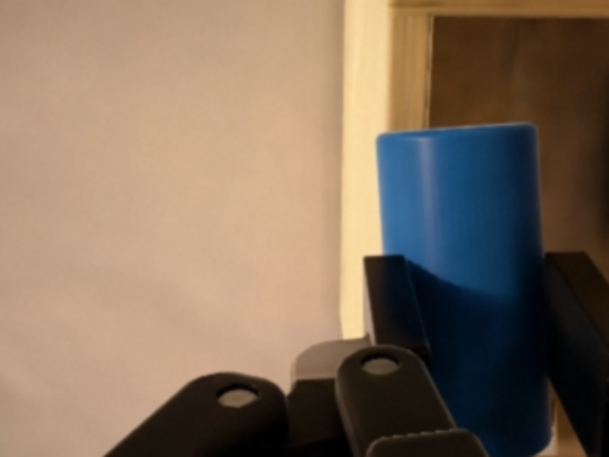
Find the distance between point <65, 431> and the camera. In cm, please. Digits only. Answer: 38.9
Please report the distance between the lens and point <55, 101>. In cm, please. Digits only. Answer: 34.7
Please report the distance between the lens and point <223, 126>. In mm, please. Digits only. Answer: 351
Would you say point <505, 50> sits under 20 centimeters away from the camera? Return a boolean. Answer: false
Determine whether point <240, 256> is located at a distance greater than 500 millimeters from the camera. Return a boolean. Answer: false
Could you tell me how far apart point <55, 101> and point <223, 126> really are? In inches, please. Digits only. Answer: 2.4
